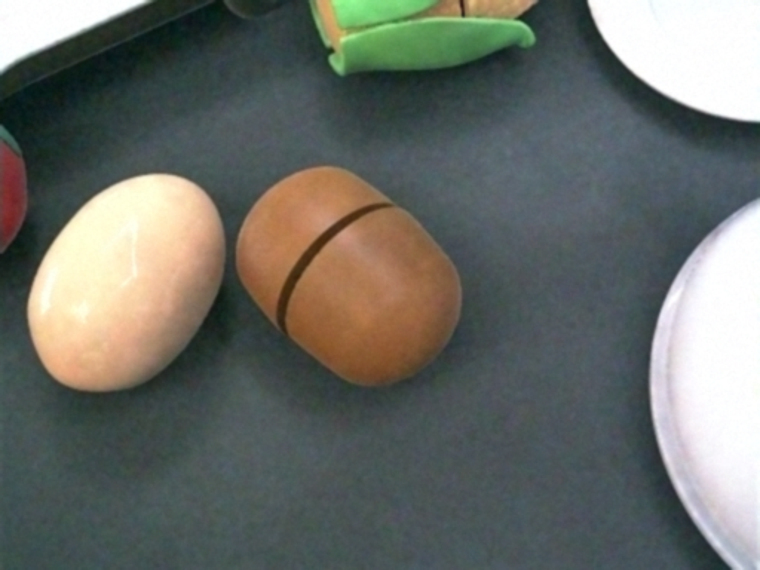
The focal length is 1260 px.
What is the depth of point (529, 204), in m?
0.35
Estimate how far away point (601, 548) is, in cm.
31.2
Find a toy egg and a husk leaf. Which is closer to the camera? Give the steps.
Toy egg: at (100, 300), depth ≈ 30.0 cm
Husk leaf: at (454, 34), depth ≈ 34.7 cm
Compare the depths: 30.0 < 34.7
Closer: toy egg
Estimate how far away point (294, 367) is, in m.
0.34
